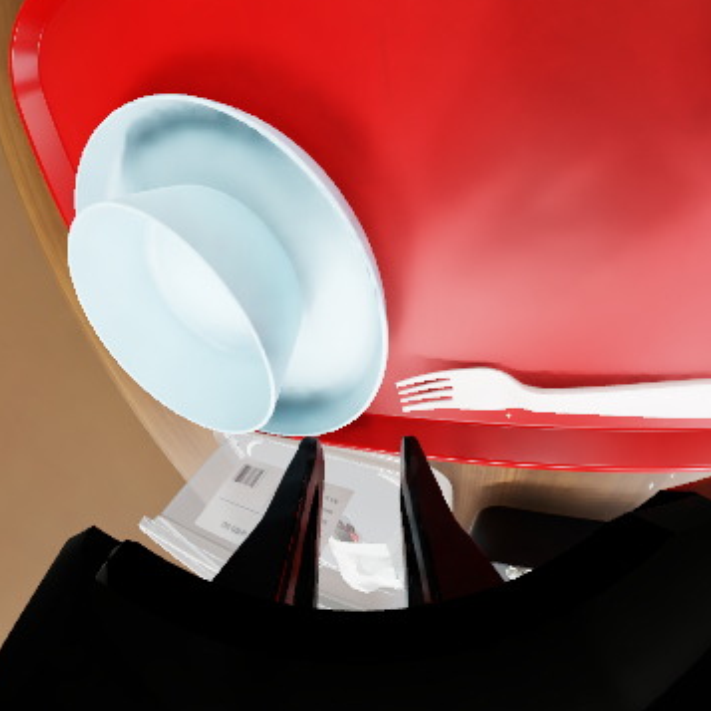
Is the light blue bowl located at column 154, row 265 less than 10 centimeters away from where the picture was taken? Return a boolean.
False
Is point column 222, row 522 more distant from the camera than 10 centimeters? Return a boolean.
True
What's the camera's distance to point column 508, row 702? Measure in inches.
0.6 inches.
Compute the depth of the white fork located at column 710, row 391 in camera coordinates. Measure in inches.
4.6 inches.
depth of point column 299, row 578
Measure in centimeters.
9.8 centimeters.
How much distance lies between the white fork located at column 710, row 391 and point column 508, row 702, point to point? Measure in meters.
0.170 meters.
